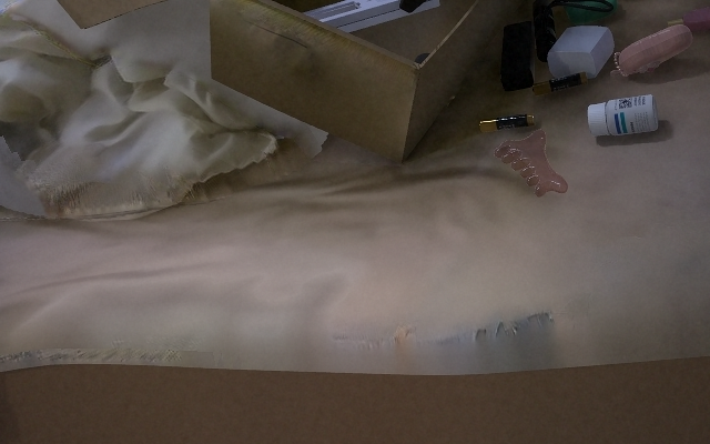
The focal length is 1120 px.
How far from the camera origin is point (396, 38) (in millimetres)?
1006

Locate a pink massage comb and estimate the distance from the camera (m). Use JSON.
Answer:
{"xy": [526, 159], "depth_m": 0.844}

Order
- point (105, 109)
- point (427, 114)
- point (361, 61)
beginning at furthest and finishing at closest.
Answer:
point (105, 109) → point (427, 114) → point (361, 61)

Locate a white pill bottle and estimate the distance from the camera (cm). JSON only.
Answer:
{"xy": [643, 114], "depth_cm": 82.3}

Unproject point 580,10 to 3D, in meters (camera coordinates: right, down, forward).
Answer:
(0.199, -0.186, 0.984)

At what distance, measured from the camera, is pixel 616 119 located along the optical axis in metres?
0.83

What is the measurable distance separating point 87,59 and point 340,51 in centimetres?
27.1

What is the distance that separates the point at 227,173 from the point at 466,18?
0.24 m

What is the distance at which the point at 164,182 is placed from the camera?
94.3 centimetres

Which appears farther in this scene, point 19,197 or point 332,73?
point 19,197

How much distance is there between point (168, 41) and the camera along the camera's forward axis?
1.00 meters

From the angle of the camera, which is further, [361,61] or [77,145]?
[77,145]

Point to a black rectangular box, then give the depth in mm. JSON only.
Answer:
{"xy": [513, 58], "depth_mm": 951}

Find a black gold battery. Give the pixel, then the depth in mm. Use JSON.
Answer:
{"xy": [580, 80], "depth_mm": 912}

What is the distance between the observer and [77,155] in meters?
0.95

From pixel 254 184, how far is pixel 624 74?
31.8 cm

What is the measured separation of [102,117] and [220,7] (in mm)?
162

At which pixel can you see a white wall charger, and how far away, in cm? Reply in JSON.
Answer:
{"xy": [598, 46], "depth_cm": 91.6}

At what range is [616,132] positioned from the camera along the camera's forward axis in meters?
0.84

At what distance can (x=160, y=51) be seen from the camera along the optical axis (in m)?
0.99

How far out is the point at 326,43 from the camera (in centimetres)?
86.2

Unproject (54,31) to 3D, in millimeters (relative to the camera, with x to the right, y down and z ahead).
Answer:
(-273, -173, 1016)
